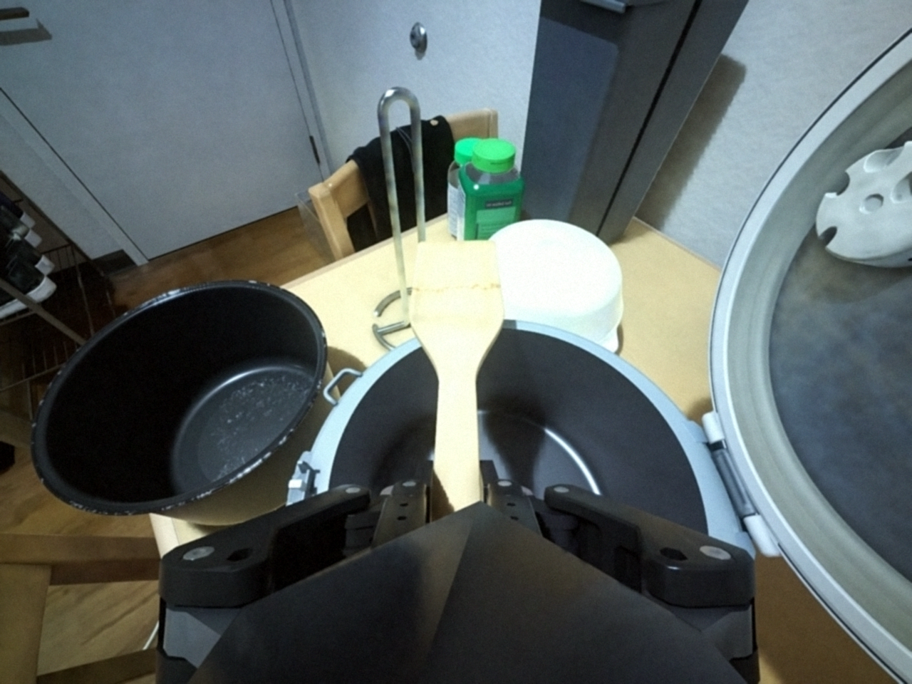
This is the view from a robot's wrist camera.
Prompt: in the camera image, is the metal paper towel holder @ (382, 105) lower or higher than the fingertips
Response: The metal paper towel holder @ (382, 105) is higher in the camera image.

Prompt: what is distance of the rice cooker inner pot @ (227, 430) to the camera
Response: Estimated at 44.1 cm.

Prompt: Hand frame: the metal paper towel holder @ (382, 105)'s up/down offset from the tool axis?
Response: 27.7 cm up in the tool frame.

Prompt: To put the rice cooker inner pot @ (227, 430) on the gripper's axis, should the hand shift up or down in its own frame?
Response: It's down.

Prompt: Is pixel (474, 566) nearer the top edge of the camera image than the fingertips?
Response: No.

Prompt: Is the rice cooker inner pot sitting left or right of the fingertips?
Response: Left, judging by the image.

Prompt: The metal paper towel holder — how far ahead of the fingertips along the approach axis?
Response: Estimated 11.7 cm.

